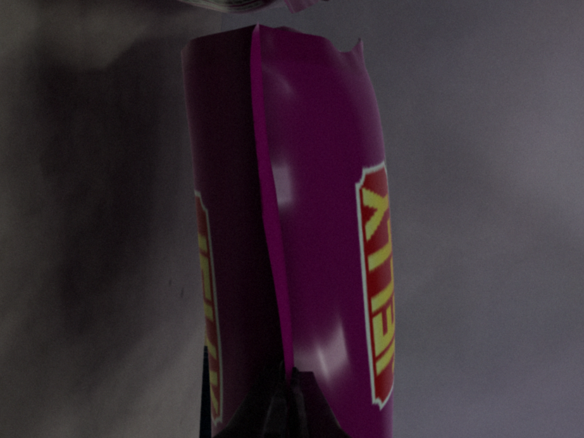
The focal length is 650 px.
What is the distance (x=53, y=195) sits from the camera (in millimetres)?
173

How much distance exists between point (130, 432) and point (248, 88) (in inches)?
6.55

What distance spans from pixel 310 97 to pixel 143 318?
0.14 meters

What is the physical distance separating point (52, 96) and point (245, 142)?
59 mm

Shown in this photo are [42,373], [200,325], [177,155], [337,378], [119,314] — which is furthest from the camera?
[200,325]

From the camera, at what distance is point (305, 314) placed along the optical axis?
0.15m

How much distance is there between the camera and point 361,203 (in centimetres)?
15.5

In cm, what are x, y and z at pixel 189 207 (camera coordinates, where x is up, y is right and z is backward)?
(0.5, -4.6, -29.5)

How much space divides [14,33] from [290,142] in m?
0.07

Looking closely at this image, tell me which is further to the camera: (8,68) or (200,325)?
(200,325)

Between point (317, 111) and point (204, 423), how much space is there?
34.2 cm

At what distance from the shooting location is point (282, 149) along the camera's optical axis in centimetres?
13.8

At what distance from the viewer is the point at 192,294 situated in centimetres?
31.6

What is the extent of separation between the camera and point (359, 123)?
0.15 metres

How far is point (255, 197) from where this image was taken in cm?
14.2

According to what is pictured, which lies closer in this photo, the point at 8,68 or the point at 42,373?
the point at 8,68

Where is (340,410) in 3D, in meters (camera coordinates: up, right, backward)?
(-0.046, 0.012, -0.158)

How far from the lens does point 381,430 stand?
0.17 m

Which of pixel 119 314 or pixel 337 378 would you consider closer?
pixel 337 378

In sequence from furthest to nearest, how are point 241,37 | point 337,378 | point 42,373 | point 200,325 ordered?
point 200,325, point 42,373, point 337,378, point 241,37

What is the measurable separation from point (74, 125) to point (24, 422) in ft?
0.26

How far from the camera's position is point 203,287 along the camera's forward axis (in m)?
0.17

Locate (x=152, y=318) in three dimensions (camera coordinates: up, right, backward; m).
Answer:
(-0.040, -0.055, -0.262)
